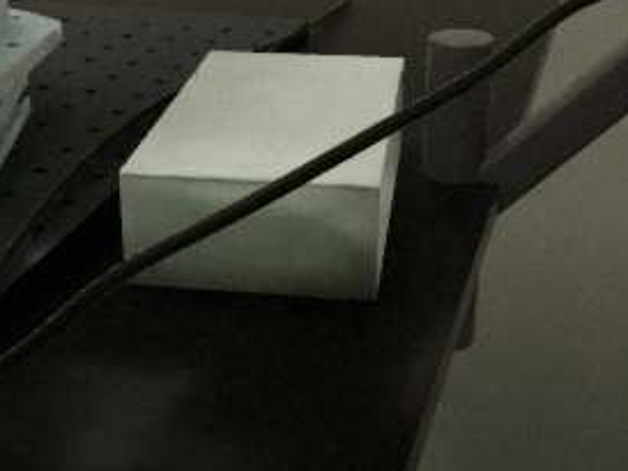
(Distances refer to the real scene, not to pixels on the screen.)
The straight-line distance between pixel (12,180) and pixel (601,226) is 1.15 m.
The straight-line distance between pixel (504,272) and pixel (118,371) is 1.26 m.
The straight-line distance between pixel (532,269) and pixel (171,389) is 1.26 m.
Of pixel (12,180) and pixel (601,226), the one in front from the camera's view is pixel (12,180).
In terms of distance to the camera, between pixel (118,371) and pixel (532,269) the larger belongs to pixel (532,269).
From where the picture was taken, pixel (14,233) is about 0.41 m away.
